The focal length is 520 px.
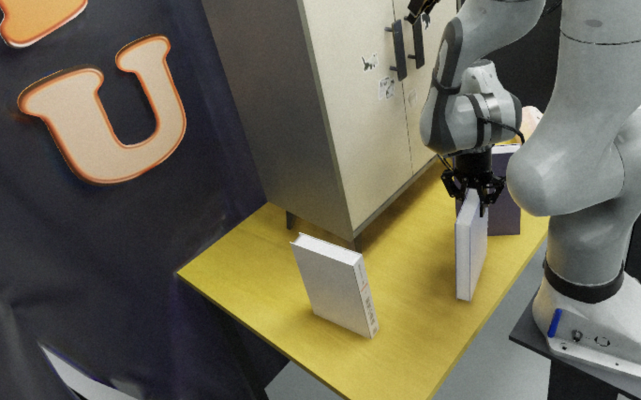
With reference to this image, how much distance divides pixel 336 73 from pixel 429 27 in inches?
13.46

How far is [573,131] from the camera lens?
0.617 metres

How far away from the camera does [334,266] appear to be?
1.082 m

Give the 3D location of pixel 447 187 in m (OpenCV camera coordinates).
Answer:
(0.279, -0.028, 1.119)

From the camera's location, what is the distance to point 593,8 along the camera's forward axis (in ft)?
1.747

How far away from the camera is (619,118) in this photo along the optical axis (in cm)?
59.1

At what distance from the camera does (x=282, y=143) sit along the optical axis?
123.8cm

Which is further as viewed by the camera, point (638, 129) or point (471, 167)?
point (471, 167)

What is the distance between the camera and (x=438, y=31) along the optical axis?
1272 mm

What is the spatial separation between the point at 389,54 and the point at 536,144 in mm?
582

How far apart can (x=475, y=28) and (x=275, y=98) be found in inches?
20.70

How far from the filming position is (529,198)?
662 millimetres

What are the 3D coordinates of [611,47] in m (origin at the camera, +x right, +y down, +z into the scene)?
(0.322, -0.169, 0.544)

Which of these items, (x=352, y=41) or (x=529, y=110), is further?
(x=529, y=110)

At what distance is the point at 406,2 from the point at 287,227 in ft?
2.378

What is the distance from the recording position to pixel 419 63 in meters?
1.197

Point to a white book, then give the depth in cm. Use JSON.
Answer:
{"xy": [349, 301], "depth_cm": 113.9}

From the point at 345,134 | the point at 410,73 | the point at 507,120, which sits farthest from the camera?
the point at 410,73

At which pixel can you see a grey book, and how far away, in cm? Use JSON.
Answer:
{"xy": [466, 234], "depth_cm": 107.9}
